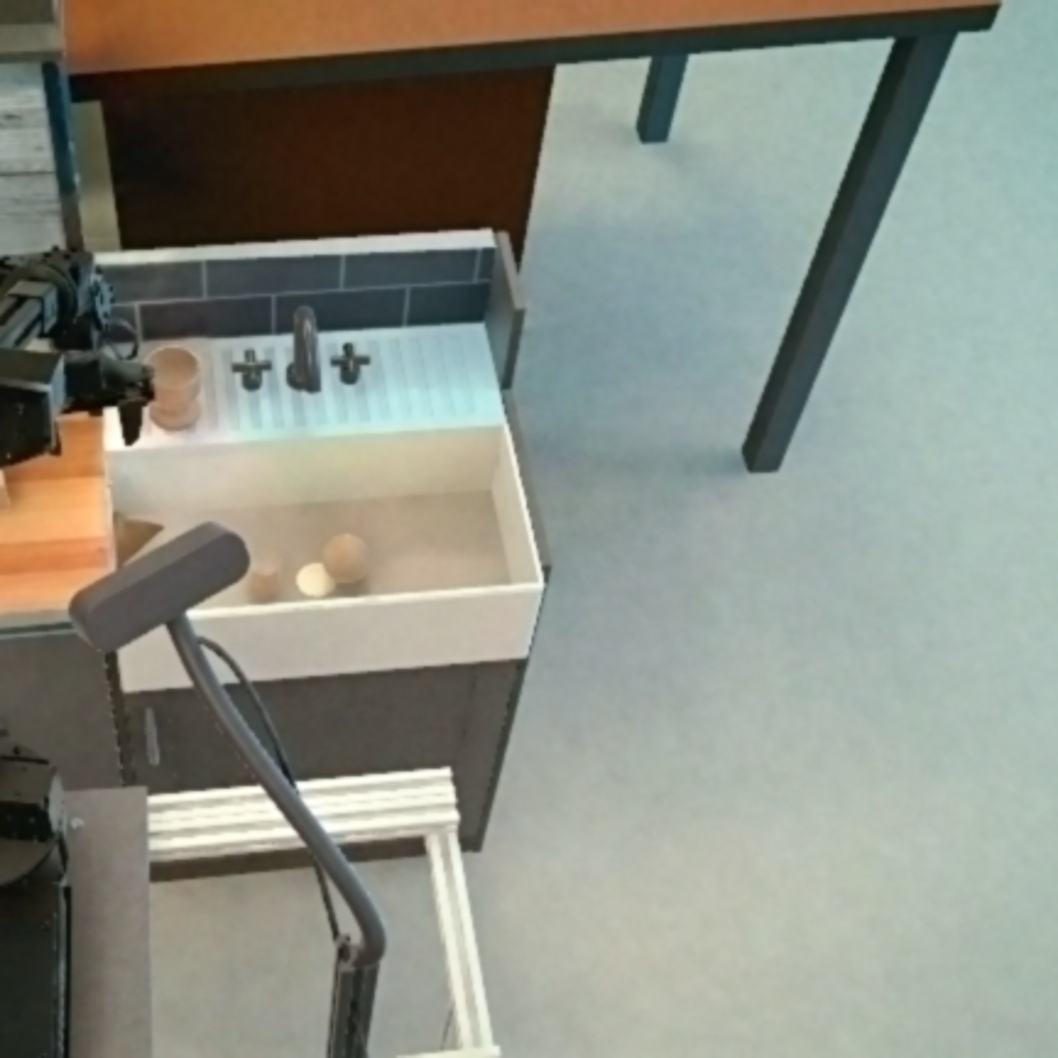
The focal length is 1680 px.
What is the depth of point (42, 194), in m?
1.26
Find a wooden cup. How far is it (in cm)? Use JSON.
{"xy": [175, 388], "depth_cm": 135.0}
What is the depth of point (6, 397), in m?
0.84
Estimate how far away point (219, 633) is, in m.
1.31
